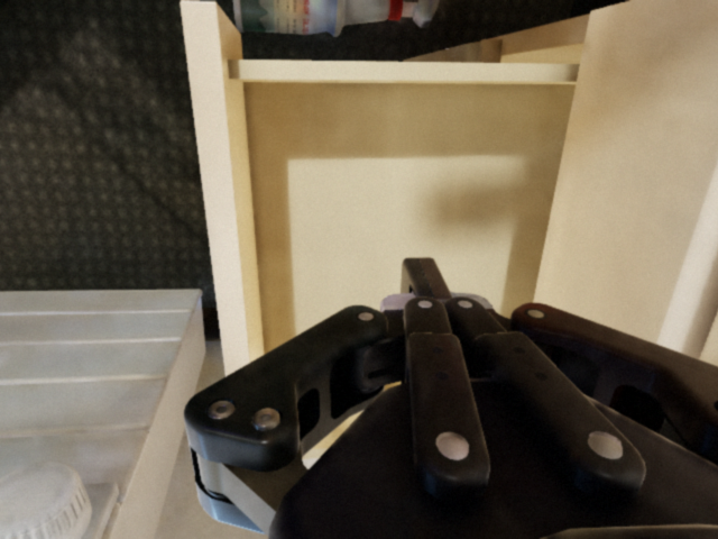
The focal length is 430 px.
Distance of the surface at (x=480, y=498) from the lens? I need it in mm. -> Roughly 68 millimeters.
Which one's further back, the surface at (x=493, y=503) or the surface at (x=62, y=42)? -> The surface at (x=62, y=42).
what is distance between the surface at (x=493, y=503) and the surface at (x=462, y=144)
I need it in mm. -> Roughly 378 millimeters.
Is the camera closer to the surface at (x=540, y=39) than to the surface at (x=72, y=156)? -> Yes.
Please estimate how far the surface at (x=62, y=42) lies from the surface at (x=342, y=117). I need it in mm. -> Roughly 554 millimeters.
What depth does the camera see the surface at (x=462, y=144) at? I need it in mm. -> Roughly 404 millimeters.
I'd like the distance from the camera to the surface at (x=342, y=117). I need it in mm. -> Roughly 377 millimeters.
